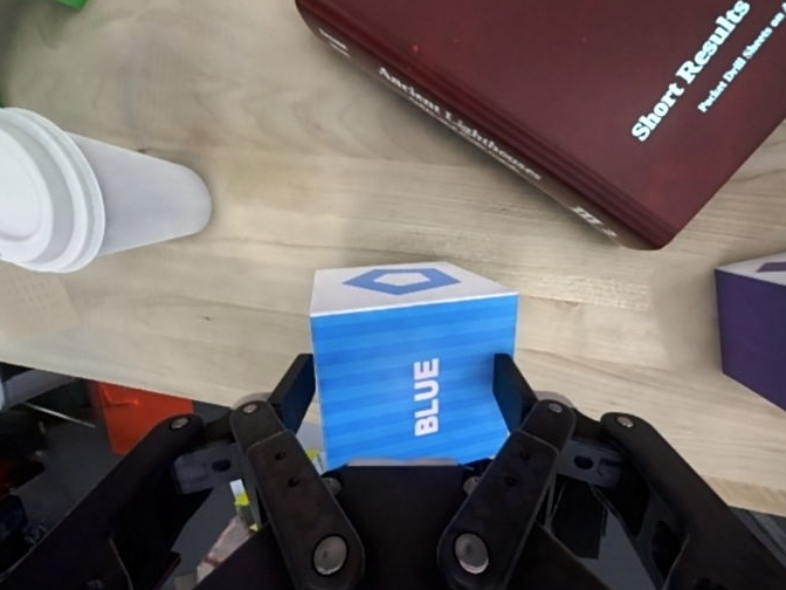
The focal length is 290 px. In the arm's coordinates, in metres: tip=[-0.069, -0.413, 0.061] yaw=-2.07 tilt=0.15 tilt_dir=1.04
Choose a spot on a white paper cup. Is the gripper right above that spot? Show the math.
White paper cup: pixel (179, 208)
Spot straight below the gripper: (419, 313)
Error right in the picture ≈ -0.167 m
Error up in the picture ≈ 0.077 m
Picture right, in the arm's axes = (cos(yaw), sin(yaw)) = (cos(-2.07), sin(-2.07)) = (-0.479, -0.878)
Picture up, in the arm's axes = (-sin(yaw), cos(yaw)) = (0.878, -0.479)
Move = error right × picture right + error up × picture up = -0.167 × (-0.479, -0.878) + 0.077 × (0.878, -0.479) = (0.148, 0.110) m
New position = tip + move = (-0.069, -0.413) + (0.148, 0.110) = (0.079, -0.303) m
Length of the move = √(0.148² + 0.110²) = 0.184 m
Lined up (within 0.02 m)? 0.184 ≥ 0.02, so no
